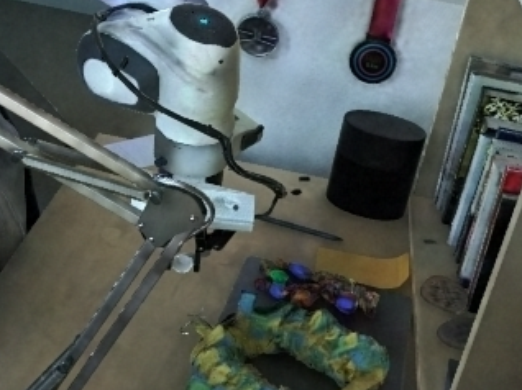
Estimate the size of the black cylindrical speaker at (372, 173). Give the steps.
Physical size ≈ 17.6 cm
Endpoints: (362, 216), (388, 114)
Size in the image = sqrt((388 - 362)^2 + (216 - 114)^2) = 105 px
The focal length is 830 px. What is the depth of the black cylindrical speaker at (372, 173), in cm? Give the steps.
Distance from the camera = focal length * physical size / size in the image = 830 * 17.6 / 105 = 139.1 cm
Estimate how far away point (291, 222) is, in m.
1.35
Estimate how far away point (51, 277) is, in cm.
112.2
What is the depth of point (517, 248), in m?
0.82
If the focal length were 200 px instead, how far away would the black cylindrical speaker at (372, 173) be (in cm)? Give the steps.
Distance from the camera = focal length * physical size / size in the image = 200 * 17.6 / 105 = 33.5 cm
